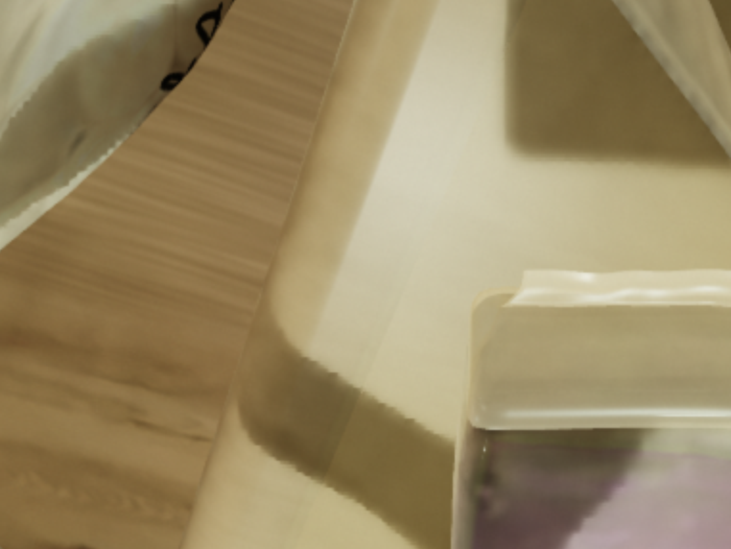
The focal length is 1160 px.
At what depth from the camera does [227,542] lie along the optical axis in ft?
1.054

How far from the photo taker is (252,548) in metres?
0.322

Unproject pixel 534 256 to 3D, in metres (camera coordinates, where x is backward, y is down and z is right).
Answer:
(-0.254, -0.004, 0.037)

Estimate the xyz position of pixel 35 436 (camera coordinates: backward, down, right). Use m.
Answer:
(-1.419, 0.197, -0.400)

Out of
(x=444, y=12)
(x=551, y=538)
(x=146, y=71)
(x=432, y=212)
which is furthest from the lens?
(x=146, y=71)

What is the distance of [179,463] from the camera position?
1.426 metres

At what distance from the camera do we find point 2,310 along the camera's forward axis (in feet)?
4.272

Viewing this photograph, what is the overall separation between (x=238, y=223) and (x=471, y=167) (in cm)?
97.3

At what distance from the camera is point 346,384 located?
28.2cm

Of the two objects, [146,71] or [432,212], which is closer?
[432,212]

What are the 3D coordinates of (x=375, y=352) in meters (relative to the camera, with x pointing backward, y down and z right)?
(-0.275, 0.019, 0.002)

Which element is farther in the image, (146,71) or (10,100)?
(146,71)

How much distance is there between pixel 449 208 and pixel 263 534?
0.392 feet

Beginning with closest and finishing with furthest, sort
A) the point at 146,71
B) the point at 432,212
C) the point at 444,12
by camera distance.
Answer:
the point at 444,12 → the point at 432,212 → the point at 146,71

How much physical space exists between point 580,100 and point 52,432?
127.5 cm

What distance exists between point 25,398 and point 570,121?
124.2 cm

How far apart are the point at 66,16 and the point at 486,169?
9.3 cm

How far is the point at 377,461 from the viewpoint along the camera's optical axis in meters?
0.297

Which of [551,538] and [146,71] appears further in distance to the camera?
[146,71]

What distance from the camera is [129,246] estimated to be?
123.4cm

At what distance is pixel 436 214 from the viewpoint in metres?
0.250

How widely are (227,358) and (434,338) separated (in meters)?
1.062

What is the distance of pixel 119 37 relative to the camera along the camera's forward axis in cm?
27.5
